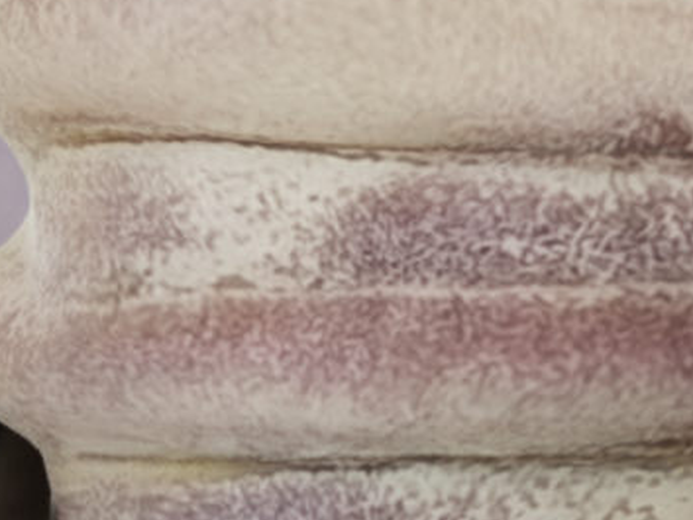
Depth of the spot at (642, 450) from the viewer? 94 mm
For this image, determine the depth of the spot at (89, 195). 103 mm
Give me the depth of the spot at (224, 246). 98 mm
